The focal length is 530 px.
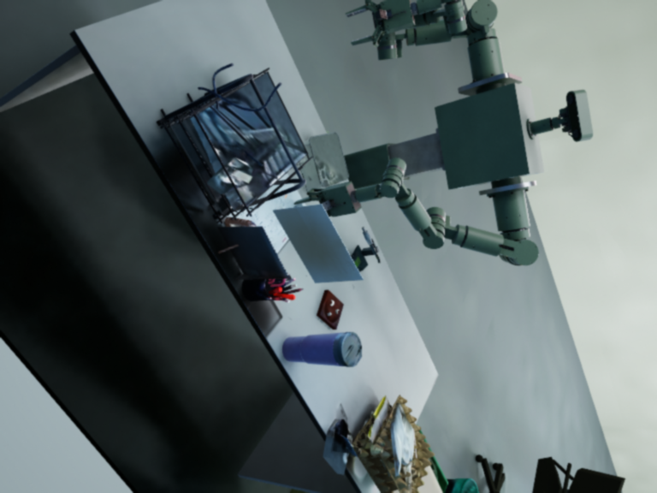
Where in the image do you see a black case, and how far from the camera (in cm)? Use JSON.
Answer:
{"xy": [346, 436], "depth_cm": 178.1}

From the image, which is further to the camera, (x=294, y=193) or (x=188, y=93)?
(x=294, y=193)

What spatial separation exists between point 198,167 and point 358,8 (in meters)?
0.806

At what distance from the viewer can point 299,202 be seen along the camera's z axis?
175.0cm

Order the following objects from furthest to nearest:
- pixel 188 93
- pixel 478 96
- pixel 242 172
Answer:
pixel 478 96, pixel 188 93, pixel 242 172

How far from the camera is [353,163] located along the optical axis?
2.132 metres

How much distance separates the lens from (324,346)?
154.1 centimetres

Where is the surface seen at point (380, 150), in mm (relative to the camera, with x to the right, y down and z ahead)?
(200, -372, 2051)

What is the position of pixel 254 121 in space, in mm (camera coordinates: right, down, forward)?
(-200, -336, 1435)

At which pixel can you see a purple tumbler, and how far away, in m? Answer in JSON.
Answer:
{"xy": [322, 343], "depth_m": 1.550}

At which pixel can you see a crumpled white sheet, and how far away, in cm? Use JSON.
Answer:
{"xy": [404, 452], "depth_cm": 177.1}

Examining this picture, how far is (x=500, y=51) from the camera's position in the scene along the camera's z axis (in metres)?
1.799

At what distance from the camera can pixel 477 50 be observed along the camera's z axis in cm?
179.5

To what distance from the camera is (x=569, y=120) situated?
5.475ft

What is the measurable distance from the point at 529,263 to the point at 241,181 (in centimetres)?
102.6

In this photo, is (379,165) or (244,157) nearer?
(244,157)

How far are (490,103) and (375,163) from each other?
1.611 ft

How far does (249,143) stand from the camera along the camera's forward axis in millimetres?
1410

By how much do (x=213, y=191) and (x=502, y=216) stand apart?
99.2cm

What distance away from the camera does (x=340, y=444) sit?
1751 mm

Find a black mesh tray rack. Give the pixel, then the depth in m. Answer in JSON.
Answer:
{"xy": [217, 144], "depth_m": 1.288}

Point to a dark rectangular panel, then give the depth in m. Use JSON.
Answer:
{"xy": [256, 249], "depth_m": 1.421}
